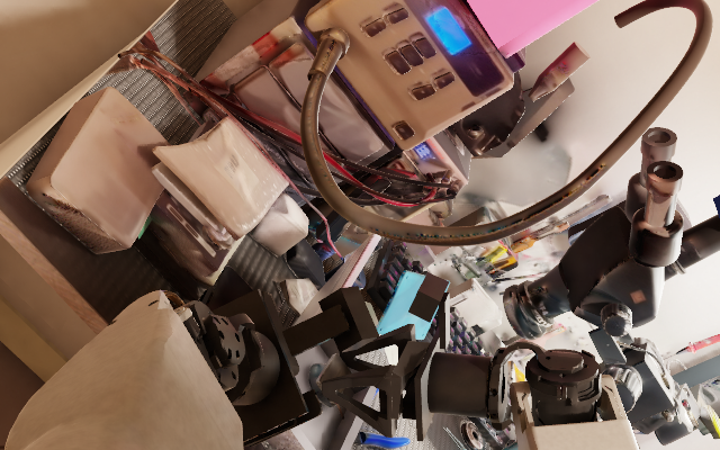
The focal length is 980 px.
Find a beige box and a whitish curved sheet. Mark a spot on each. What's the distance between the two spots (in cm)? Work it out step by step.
Beige box: pixel (116, 190), depth: about 84.3 cm
Whitish curved sheet: pixel (245, 192), depth: about 94.2 cm
Offset across the image: about 10.0 cm
Depth offset = 94.2 - 84.3 = 9.9 cm
Straight-line distance = sqrt(offset across the image^2 + depth offset^2) = sqrt(10.0^2 + 9.9^2) = 14.1 cm
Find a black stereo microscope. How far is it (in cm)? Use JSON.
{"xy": [610, 266], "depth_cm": 112.2}
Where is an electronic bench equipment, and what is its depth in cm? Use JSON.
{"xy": [404, 66], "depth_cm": 101.8}
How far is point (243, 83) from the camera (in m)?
1.058
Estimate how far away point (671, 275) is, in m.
1.148
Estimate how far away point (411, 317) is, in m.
1.155
